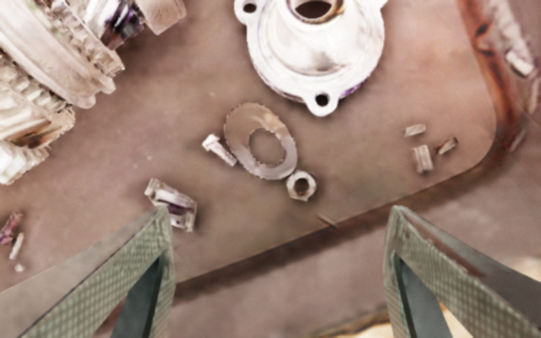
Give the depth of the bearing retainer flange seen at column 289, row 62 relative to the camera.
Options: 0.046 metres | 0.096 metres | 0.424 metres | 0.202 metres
0.202 metres
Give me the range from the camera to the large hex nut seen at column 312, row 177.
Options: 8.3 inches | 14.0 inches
8.3 inches
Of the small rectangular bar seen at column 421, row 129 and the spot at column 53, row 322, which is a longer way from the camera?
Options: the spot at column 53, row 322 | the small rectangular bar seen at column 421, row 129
the small rectangular bar seen at column 421, row 129
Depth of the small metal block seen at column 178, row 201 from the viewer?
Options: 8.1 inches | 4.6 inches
8.1 inches
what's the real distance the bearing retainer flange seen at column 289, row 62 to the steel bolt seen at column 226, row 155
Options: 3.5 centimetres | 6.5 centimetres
6.5 centimetres
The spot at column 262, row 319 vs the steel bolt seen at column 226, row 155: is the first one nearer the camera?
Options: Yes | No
Yes
